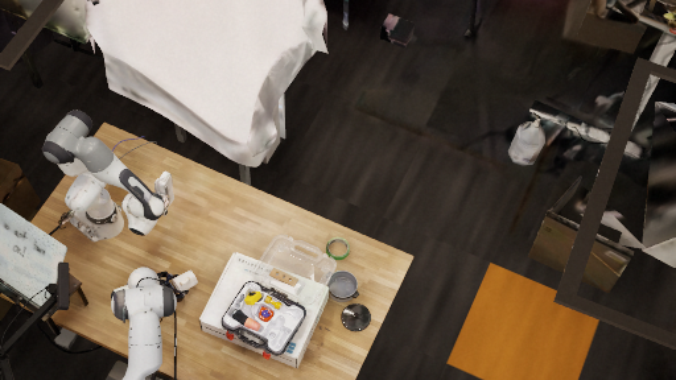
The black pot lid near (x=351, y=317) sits 382 cm from the camera.
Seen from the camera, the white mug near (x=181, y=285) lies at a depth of 381 cm.
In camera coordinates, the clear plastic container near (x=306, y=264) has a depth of 383 cm.
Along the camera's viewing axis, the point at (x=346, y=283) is 391 cm out.
